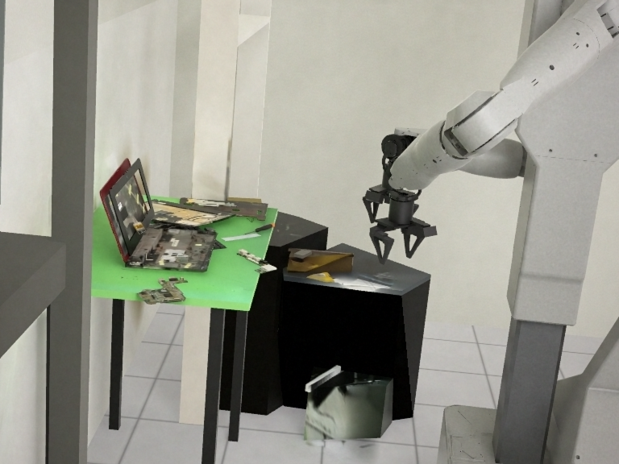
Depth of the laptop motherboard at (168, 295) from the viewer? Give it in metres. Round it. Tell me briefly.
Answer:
Around 2.2 metres.
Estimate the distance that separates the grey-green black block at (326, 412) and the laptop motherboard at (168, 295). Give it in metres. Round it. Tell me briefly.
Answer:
About 1.1 metres, straight-line.
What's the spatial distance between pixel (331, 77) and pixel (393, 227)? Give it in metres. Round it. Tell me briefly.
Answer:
It's about 1.7 metres.
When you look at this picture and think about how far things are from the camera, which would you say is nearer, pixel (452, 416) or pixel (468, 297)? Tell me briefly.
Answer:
The nearer one is pixel (452, 416).
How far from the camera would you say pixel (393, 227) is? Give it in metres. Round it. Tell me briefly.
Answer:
Close to 2.4 metres.
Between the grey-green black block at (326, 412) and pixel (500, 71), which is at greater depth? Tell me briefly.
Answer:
Farther: pixel (500, 71)
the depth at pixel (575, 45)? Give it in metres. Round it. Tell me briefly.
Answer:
2.0 metres or so.
